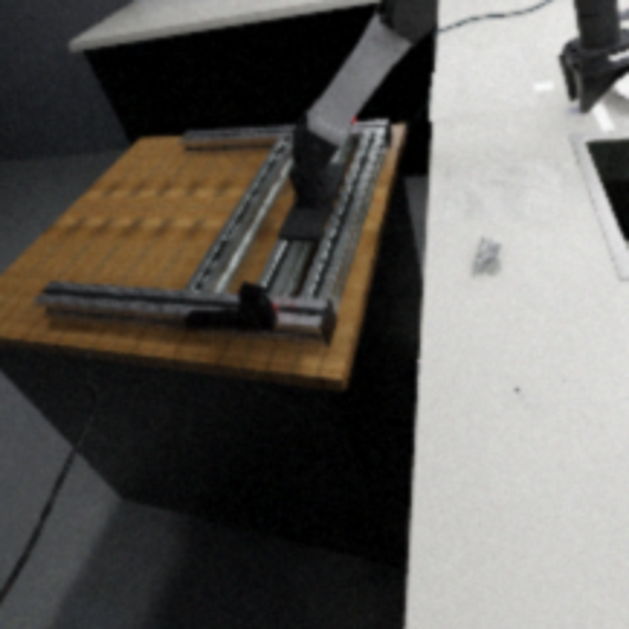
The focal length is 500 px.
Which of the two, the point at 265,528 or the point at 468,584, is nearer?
the point at 468,584

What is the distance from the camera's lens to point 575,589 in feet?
1.37

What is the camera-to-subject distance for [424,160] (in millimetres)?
1926

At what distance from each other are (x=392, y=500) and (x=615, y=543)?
0.73m

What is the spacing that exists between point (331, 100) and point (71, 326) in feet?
1.84

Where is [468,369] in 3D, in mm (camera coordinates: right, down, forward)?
(154, 35, 528)

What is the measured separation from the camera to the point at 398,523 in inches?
47.03

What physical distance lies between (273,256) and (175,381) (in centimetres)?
24.7

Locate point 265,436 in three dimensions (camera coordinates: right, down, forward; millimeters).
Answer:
(-72, 156, 923)

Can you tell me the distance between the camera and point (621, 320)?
51.3cm

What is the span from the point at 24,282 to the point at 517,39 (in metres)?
1.11

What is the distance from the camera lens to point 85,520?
1.55 meters

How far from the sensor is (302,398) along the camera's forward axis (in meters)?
0.79

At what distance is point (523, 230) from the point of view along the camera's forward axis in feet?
2.01

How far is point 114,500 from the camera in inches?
61.47
